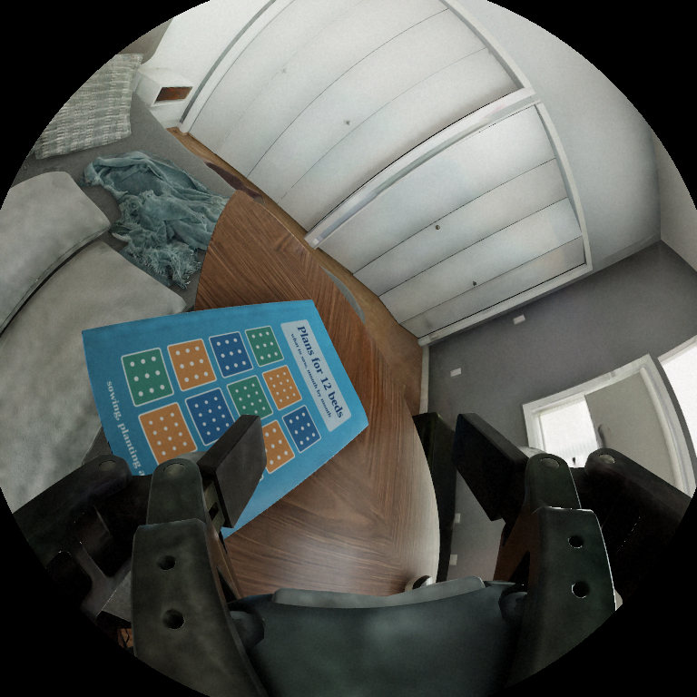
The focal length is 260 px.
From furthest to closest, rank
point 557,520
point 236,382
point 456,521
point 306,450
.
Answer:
1. point 456,521
2. point 306,450
3. point 236,382
4. point 557,520

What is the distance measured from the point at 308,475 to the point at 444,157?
1965 millimetres

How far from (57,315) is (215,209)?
636 millimetres

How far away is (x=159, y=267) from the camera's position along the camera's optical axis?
0.56 m

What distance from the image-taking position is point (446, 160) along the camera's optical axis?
1373 millimetres

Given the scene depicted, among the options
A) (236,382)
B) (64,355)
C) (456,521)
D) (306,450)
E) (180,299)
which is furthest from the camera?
(456,521)

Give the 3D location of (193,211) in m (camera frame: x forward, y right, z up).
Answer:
(0.656, -0.505, 0.446)

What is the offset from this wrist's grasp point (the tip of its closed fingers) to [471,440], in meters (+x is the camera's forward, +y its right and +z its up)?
(-0.023, 0.036, 0.002)

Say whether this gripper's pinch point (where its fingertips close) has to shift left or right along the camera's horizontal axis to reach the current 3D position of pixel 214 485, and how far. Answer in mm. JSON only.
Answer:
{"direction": "left", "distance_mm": 38}

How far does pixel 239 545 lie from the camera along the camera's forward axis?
15.1cm

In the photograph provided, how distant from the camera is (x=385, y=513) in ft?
0.97

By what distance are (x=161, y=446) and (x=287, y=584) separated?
0.17m

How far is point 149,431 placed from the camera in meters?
0.12

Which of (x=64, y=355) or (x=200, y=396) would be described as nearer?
(x=200, y=396)

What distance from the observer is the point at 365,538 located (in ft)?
0.82

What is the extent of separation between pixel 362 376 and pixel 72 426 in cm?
51.1

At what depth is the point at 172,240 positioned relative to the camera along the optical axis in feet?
1.96

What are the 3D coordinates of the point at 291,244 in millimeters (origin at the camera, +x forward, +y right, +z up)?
(356, -84, 154)

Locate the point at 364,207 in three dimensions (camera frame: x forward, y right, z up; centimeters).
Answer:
(174.9, 12.0, 106.5)

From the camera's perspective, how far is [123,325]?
0.12 metres

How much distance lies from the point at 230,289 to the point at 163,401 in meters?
0.15

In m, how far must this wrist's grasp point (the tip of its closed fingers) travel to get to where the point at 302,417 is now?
0.13

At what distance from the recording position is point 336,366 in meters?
0.28

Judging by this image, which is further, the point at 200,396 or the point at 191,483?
the point at 200,396

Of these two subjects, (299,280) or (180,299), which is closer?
(299,280)

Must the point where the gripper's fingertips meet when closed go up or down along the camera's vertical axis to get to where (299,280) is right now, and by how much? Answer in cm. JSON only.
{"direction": "up", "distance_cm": 12.5}

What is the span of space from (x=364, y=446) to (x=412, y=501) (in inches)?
5.70
